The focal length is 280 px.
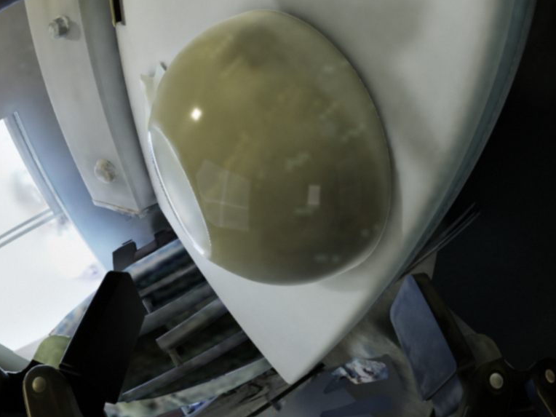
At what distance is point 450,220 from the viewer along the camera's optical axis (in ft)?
2.847

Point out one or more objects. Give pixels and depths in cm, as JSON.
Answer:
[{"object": "bowl", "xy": [241, 153], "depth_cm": 7.7}]

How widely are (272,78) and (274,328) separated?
10.62 inches

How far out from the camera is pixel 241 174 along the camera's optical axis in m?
0.079

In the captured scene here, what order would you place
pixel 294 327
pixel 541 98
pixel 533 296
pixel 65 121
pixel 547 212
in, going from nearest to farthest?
pixel 294 327, pixel 65 121, pixel 541 98, pixel 547 212, pixel 533 296

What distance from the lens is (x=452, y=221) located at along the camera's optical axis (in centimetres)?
86.3

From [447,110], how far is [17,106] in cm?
98.1

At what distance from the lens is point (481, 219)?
0.897m

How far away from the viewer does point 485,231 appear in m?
0.899

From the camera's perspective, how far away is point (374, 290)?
0.125 metres

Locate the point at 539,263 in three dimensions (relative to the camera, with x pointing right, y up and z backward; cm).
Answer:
(102.0, -23.2, -71.7)

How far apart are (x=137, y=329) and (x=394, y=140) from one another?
0.102 metres

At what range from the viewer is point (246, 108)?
0.074m

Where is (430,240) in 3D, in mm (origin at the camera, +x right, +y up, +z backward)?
(497, -109, -802)

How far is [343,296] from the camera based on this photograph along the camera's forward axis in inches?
5.70

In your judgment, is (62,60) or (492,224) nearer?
(62,60)

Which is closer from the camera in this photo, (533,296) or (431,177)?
(431,177)

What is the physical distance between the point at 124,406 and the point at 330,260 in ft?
1.976
